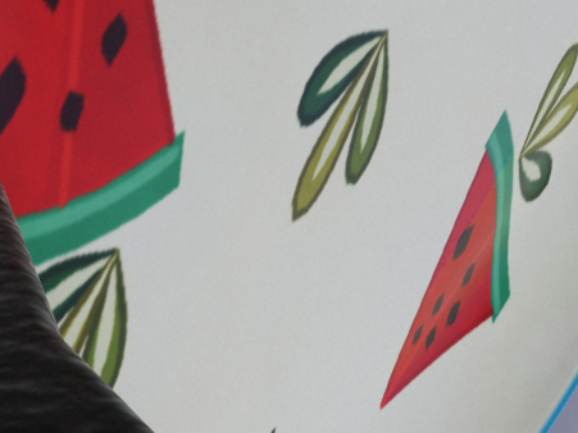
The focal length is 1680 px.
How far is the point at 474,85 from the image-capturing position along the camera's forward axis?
191 mm

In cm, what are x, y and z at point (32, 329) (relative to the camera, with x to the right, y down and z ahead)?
(-1.1, 0.5, 6.9)

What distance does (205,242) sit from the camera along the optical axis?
0.14 metres

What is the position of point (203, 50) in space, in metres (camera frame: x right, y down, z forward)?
(-0.007, -0.013, 0.131)

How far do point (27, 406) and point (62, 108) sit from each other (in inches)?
2.20

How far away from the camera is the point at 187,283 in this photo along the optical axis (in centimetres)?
14.5

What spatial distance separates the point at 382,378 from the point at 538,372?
38 mm

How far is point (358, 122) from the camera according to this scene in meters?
0.17

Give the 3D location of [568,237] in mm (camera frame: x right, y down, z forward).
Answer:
(38, 3, 238)

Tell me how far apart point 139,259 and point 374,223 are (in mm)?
50

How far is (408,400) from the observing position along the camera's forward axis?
21.3 cm

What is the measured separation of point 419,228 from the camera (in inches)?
7.62

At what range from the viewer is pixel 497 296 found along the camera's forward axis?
22.8cm

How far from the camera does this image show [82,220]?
0.12 meters

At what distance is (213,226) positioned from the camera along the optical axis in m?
0.14
